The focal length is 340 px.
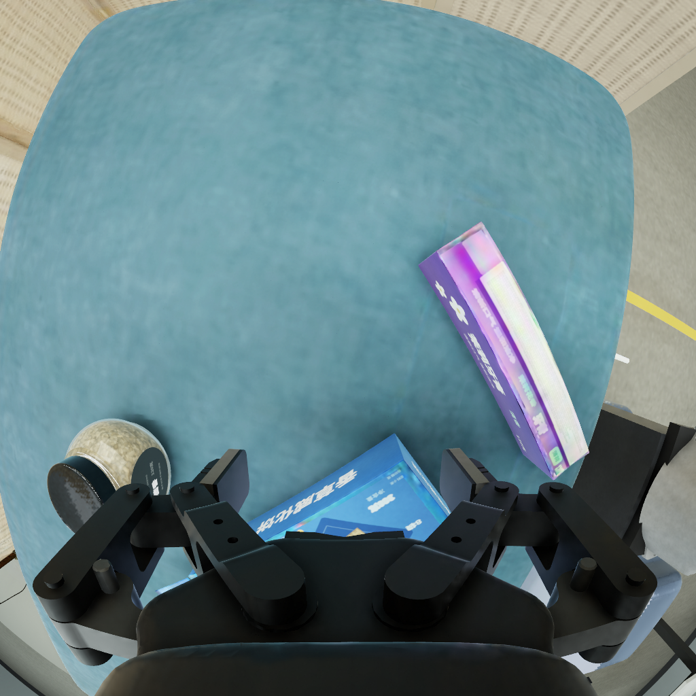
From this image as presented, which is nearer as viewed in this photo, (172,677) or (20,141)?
(172,677)

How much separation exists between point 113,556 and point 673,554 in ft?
1.58

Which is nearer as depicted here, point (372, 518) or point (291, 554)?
point (291, 554)

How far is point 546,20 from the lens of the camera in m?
0.36

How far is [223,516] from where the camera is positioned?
7.5 centimetres

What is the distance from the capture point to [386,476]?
213 millimetres

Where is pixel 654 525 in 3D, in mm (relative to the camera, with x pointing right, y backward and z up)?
(346, -238, -200)

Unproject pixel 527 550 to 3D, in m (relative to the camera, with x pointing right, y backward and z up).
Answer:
(0.061, -0.092, -0.069)

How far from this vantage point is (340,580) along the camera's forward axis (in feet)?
0.20

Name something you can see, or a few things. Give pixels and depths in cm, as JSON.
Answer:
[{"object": "purple box", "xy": [518, 346], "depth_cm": 20.3}]

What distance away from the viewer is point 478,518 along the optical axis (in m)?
0.07

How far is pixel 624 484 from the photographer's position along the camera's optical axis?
0.988ft

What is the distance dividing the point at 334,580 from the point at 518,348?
18.8 cm

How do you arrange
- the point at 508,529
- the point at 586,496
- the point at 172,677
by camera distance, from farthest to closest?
the point at 586,496 > the point at 508,529 > the point at 172,677

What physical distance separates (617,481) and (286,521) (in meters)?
0.40

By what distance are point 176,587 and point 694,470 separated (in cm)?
44.9

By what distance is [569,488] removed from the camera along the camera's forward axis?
0.293 feet

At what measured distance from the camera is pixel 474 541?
6.4 cm
